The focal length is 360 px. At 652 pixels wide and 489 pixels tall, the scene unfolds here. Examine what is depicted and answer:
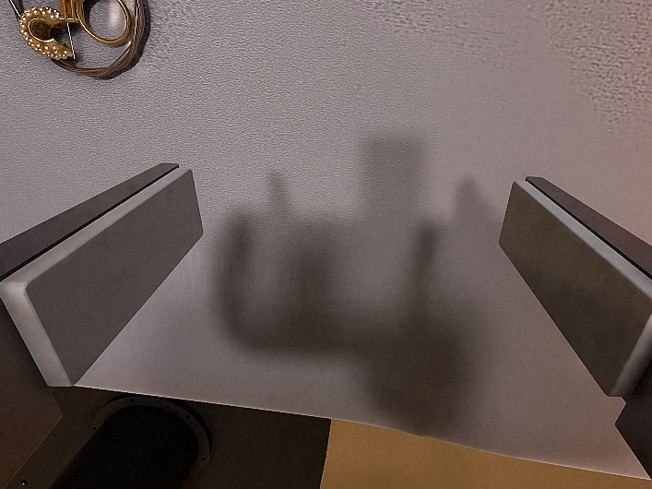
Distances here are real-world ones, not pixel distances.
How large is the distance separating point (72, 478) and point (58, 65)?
53.6 cm

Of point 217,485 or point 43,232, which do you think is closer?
point 43,232

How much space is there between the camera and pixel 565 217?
6.2cm

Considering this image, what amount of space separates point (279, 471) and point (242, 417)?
0.424ft

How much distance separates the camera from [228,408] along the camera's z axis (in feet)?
2.009

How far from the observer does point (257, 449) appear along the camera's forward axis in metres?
0.635

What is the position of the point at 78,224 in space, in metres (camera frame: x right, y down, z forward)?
(-0.036, -0.003, 0.060)

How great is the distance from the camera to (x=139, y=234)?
0.228 ft

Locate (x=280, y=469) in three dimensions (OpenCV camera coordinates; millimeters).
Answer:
(-66, 392, 645)

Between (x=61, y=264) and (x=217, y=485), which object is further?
(x=217, y=485)

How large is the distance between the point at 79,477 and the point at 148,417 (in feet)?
0.342

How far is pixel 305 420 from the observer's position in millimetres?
606

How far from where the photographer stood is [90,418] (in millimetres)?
645

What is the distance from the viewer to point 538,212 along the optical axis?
0.227ft

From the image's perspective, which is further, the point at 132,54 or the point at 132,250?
the point at 132,54

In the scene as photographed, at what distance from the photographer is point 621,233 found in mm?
55
